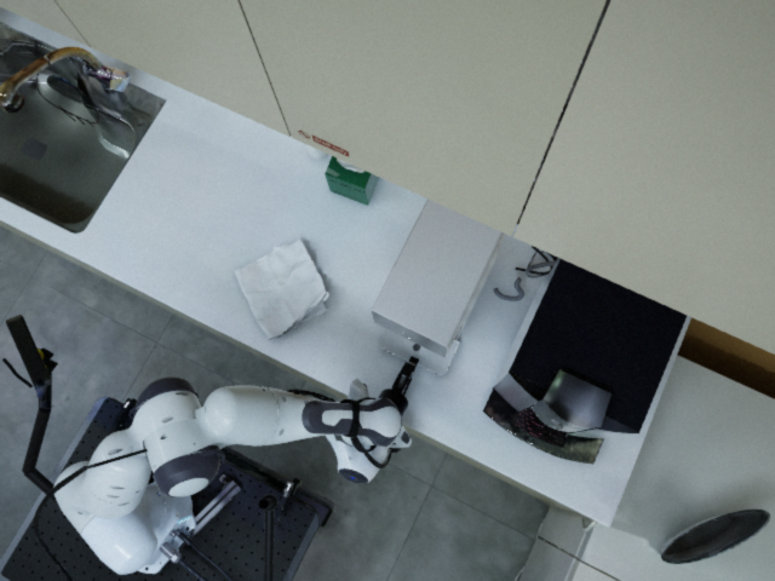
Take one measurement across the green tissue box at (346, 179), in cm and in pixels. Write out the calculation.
Physical span ≈ 16.9 cm
Edges: (316, 166), (373, 192)
Apparent span = √((373 − 316)² + (192 − 166)²) = 63 px
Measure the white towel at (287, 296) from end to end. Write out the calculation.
Physical span ≈ 20.7 cm
Edges: (266, 255), (301, 324)
Apparent span = √((301 − 266)² + (324 − 255)²) = 77 px
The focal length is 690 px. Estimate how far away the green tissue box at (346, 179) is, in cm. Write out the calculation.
Depth = focal length × physical span / apparent span = 690 × 16.9 / 63 = 185.1 cm
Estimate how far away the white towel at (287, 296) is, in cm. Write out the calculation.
Depth = focal length × physical span / apparent span = 690 × 20.7 / 77 = 185.5 cm
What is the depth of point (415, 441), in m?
2.525
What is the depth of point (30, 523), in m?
1.757
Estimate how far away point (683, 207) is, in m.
0.780
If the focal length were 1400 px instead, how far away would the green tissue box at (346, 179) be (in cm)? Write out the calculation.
Depth = focal length × physical span / apparent span = 1400 × 16.9 / 63 = 375.6 cm
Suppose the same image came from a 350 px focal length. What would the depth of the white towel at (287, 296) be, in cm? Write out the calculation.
Depth = focal length × physical span / apparent span = 350 × 20.7 / 77 = 94.1 cm
